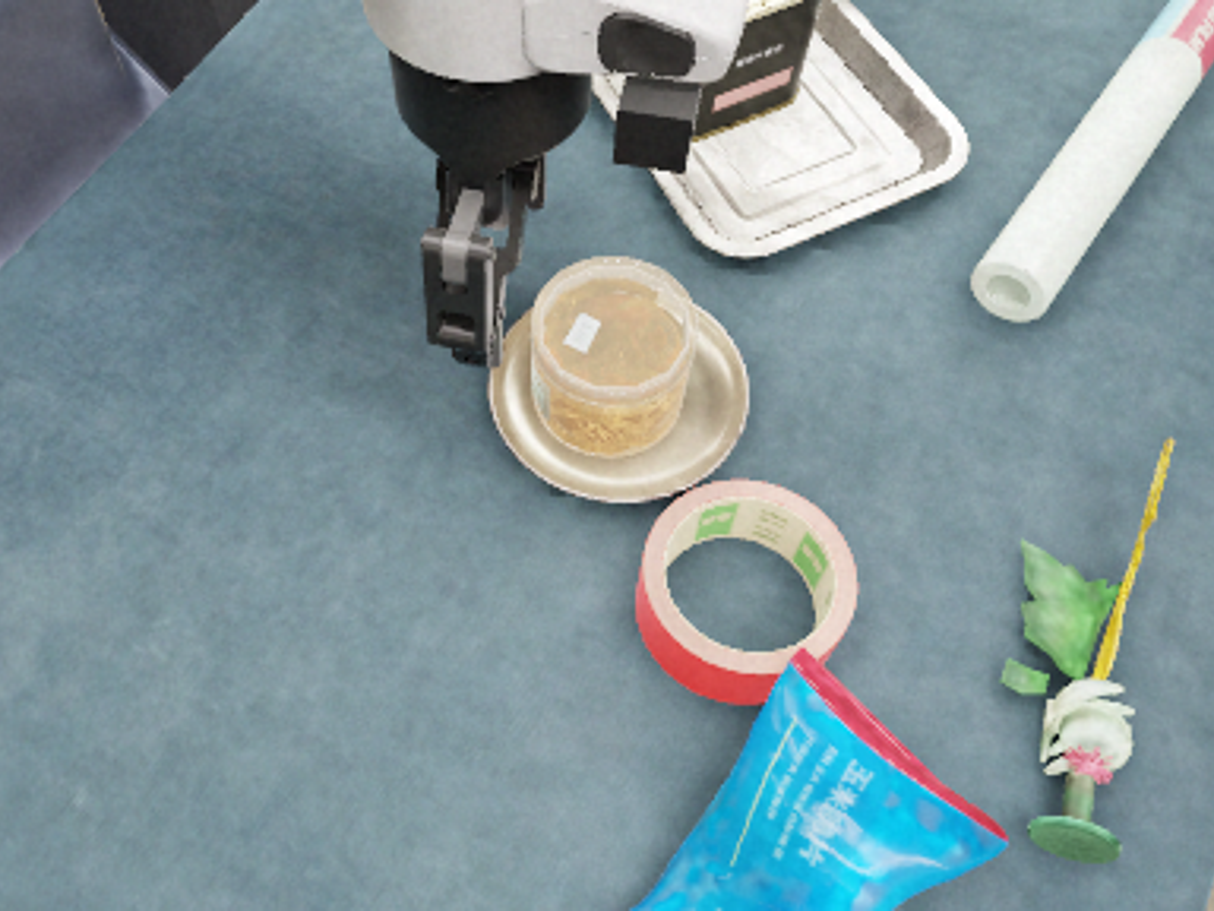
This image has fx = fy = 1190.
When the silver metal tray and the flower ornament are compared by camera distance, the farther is the silver metal tray.
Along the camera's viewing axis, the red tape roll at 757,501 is 57.7 centimeters out.
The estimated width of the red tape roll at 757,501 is 9.8 centimeters.
